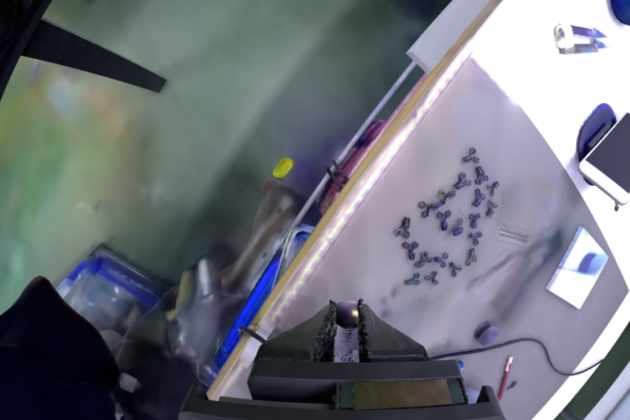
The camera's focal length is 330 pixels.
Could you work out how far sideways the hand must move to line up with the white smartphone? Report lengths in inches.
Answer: Right by 10.0 in
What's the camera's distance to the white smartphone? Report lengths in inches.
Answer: ~9.1 in
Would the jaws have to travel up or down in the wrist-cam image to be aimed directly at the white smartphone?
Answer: Up
